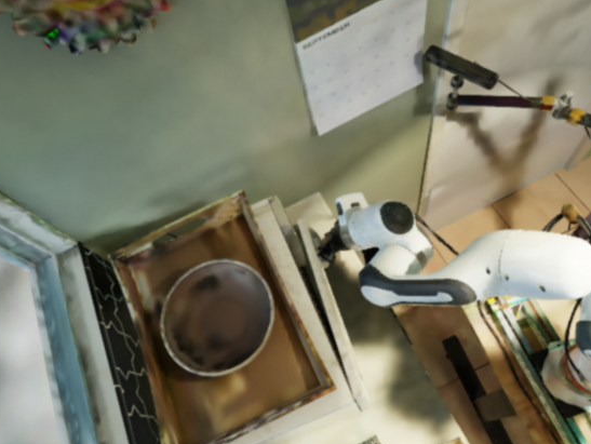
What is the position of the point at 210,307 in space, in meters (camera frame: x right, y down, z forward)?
(-0.193, 0.193, 1.025)

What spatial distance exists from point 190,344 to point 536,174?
1981 millimetres

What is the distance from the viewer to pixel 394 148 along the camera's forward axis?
57.82 inches

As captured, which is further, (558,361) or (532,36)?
(532,36)

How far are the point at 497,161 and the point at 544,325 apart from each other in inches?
33.72

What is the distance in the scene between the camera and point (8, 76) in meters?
0.74

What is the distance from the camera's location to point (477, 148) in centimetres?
176.3

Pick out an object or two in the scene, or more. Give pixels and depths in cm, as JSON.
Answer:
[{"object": "round brown dish", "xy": [210, 308], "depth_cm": 102.4}]

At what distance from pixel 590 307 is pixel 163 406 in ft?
2.58

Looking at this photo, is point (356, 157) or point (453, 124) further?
point (453, 124)

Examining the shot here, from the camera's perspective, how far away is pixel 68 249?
1.15m

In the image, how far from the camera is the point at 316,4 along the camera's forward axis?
0.88 m

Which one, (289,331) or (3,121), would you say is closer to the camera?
(3,121)

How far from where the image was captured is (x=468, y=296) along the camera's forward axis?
77.8 centimetres

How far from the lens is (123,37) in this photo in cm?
76.0

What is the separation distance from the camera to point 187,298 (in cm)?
102.1

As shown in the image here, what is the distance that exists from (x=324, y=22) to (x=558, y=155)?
1.73 meters

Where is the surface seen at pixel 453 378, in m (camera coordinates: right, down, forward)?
(0.692, 0.690, 2.028)
